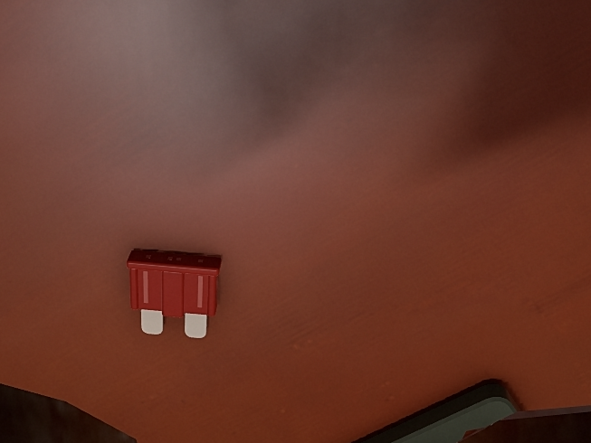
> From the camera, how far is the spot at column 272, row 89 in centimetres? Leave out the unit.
14.4
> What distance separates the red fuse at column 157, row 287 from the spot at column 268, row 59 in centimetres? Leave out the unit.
5.4
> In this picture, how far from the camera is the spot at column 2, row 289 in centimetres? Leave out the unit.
16.7
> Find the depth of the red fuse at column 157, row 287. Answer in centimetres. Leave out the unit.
16.0
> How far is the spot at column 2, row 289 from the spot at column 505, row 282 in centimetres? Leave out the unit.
11.0
